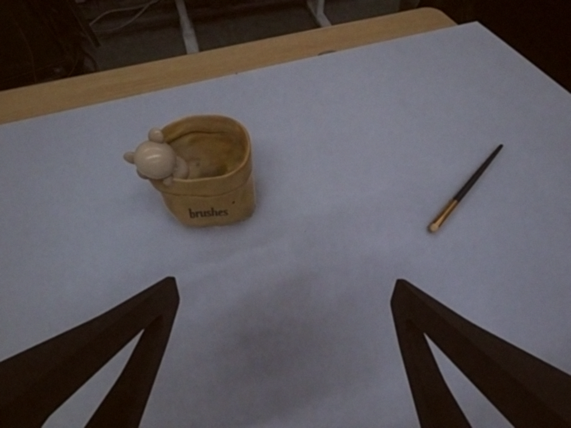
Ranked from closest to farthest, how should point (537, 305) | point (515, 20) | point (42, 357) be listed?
point (42, 357) < point (537, 305) < point (515, 20)

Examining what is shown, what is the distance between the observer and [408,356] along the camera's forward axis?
0.096 meters

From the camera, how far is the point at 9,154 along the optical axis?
29.8 cm

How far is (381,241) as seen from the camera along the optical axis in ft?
0.835

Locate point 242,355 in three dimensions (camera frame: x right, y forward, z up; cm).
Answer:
(-3.3, 20.8, -10.9)

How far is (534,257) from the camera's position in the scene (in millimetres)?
248

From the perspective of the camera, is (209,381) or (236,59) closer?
(209,381)

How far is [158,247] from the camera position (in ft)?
0.816

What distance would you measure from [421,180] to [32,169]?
413 mm

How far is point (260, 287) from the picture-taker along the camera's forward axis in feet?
0.764

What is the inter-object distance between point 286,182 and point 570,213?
285 millimetres

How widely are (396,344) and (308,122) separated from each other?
0.248 meters

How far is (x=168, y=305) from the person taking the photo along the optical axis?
4.13 inches

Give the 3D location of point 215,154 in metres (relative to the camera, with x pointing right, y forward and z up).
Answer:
(-0.067, 0.262, 0.058)

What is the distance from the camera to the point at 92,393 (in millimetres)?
196

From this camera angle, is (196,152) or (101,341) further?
(196,152)

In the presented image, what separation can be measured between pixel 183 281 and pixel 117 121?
22.0 centimetres
